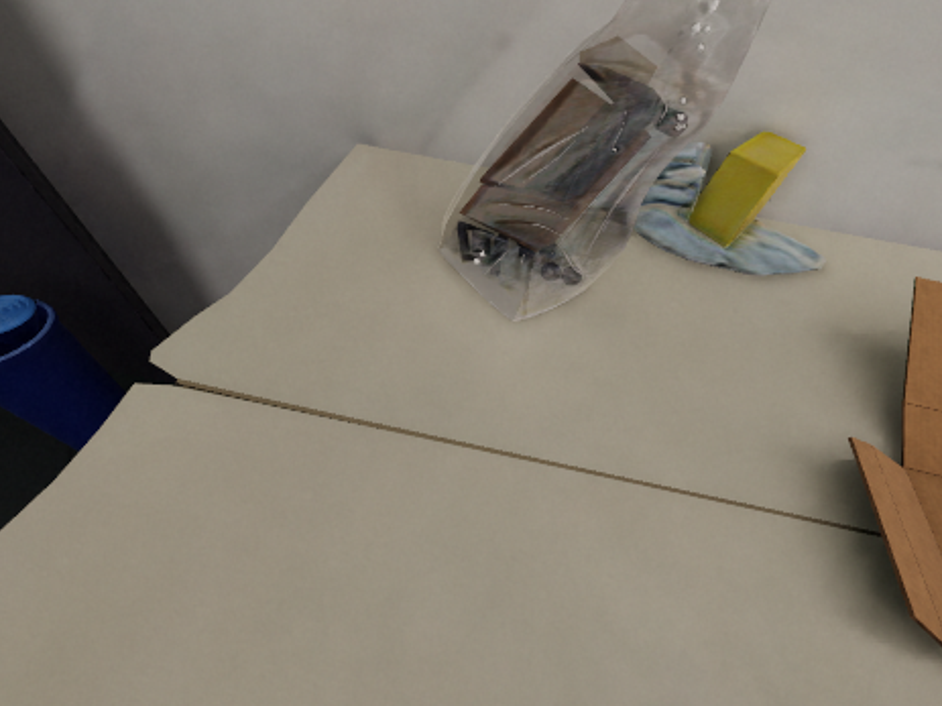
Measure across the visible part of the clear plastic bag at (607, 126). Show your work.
Actual span: about 11.1 cm
Edge pixels: (543, 79), (664, 168)
Span in pixels = sqrt((664 - 543)^2 + (168 - 79)^2) = 150 px
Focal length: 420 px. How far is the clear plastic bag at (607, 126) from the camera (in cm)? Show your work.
Distance from the camera = focal length * actual span / span in pixels = 420 * 11.1 / 150 = 31.1 cm
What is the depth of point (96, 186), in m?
0.709
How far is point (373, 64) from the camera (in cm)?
50.3
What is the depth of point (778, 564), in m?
0.269
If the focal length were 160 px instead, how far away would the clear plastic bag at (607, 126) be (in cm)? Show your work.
Distance from the camera = focal length * actual span / span in pixels = 160 * 11.1 / 150 = 11.8 cm
